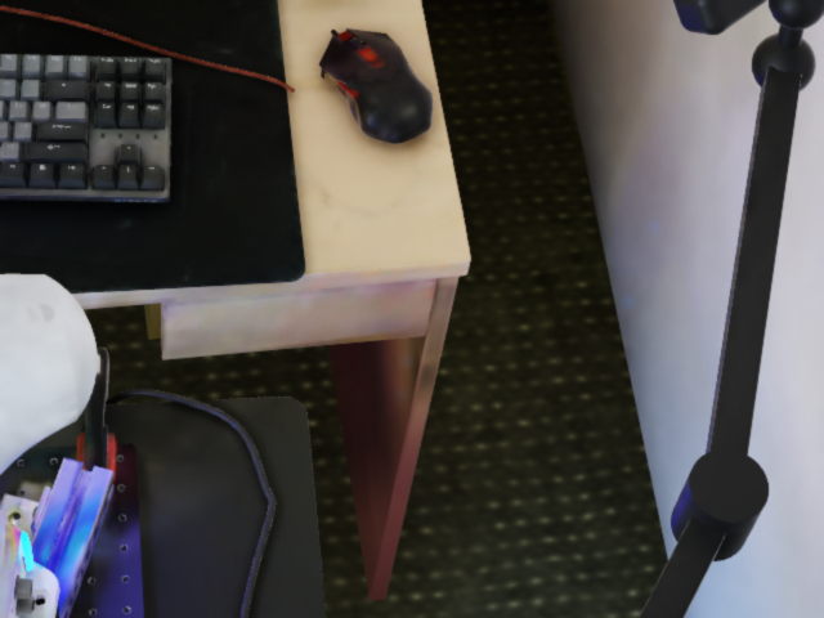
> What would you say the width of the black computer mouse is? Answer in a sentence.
I'd estimate 0.2 feet.
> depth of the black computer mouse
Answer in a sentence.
It's roughly 6.6 feet from the lens.
